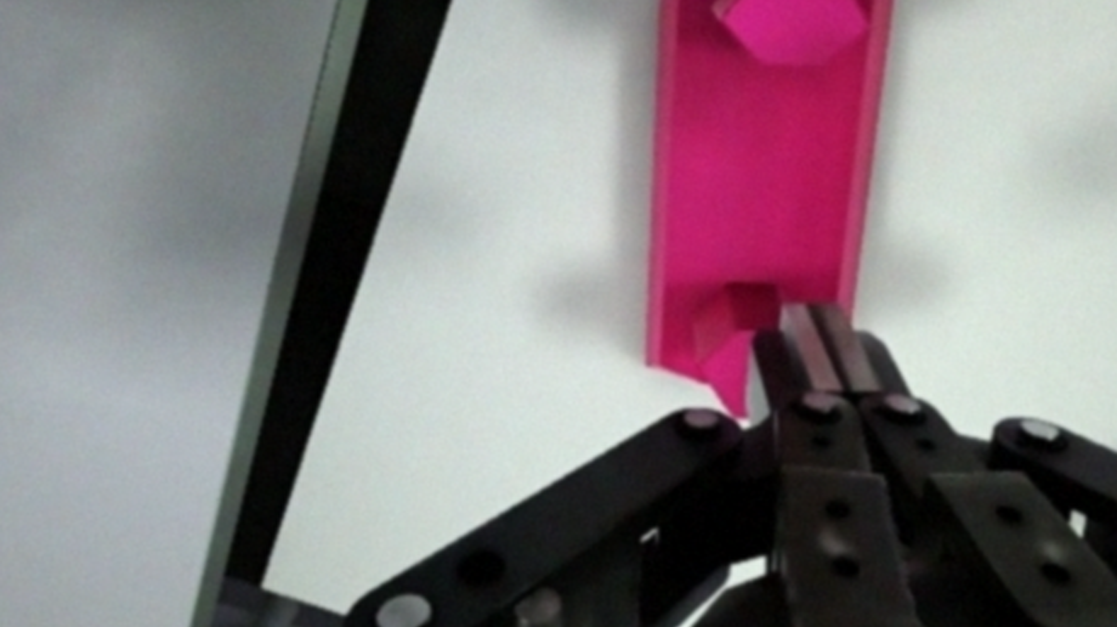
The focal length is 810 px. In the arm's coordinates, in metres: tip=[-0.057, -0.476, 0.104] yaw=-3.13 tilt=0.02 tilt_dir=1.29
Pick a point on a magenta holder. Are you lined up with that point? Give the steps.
Magenta holder: pixel (780, 54)
Spot straight below the gripper: (767, 231)
Gap right in the image ≈ -0.004 m
Gap up in the image ≈ 0.055 m
Image right, in the arm's axes = (cos(yaw), sin(yaw)) = (cos(-3.13), sin(-3.13)) = (-1.000, -0.012)
Image up, in the arm's axes = (-sin(yaw), cos(yaw)) = (0.012, -1.000)
Move = gap right × image right + gap up × image up = -0.004 × (-1.000, -0.012) + 0.055 × (0.012, -1.000) = (0.005, -0.055) m
New position = tip + move = (-0.057, -0.476) + (0.005, -0.055) = (-0.052, -0.531) m
Distance to move = √(0.005² + (-0.055)²) = 0.055 m
Lined up (within 0.02 m)? 0.055 ≥ 0.02, so no
